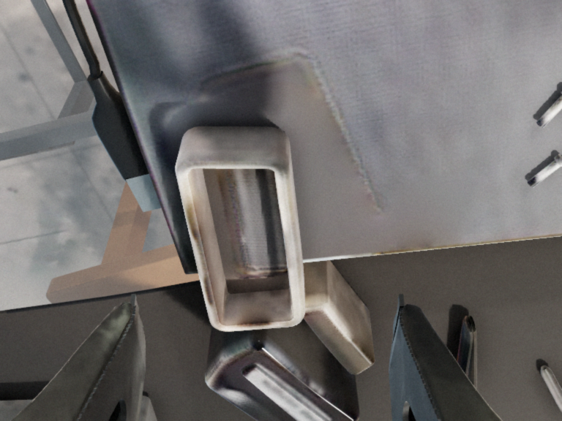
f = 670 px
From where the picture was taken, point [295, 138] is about 16.6 cm away.
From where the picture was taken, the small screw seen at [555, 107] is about 15.7 cm away.
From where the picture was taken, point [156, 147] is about 16.9 cm away.
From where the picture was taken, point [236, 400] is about 22.6 cm away.
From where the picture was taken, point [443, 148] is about 16.8 cm away.
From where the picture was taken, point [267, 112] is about 16.2 cm away.
